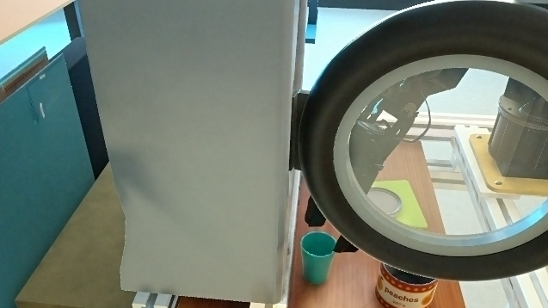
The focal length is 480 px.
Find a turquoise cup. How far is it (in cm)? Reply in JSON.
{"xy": [319, 269], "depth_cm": 55.2}
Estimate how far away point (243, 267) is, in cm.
46.6
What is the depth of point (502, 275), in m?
0.416
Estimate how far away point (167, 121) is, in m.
0.378
